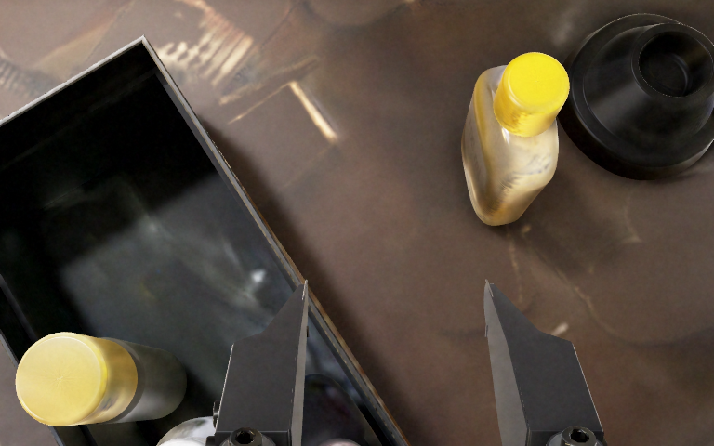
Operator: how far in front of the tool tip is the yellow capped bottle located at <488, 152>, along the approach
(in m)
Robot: Around 0.137m
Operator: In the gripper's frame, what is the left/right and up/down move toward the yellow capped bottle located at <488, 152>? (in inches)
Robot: 1.7in to the right; 1.0in down
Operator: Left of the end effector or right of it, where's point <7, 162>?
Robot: Left
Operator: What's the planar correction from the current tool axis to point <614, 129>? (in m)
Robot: 0.110m to the right; 0.041m down
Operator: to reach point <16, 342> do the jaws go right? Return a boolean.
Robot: False
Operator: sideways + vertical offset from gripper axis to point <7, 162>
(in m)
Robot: 0.151m to the left; 0.036m down
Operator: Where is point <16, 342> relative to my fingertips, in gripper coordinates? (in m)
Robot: 0.135m to the left; 0.082m down; 0.092m forward
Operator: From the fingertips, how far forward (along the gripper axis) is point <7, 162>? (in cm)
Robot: Around 15.2cm
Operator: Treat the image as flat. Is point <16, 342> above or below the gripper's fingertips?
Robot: Below
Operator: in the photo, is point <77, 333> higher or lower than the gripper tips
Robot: Lower
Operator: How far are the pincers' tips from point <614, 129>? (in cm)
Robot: Around 23.3cm
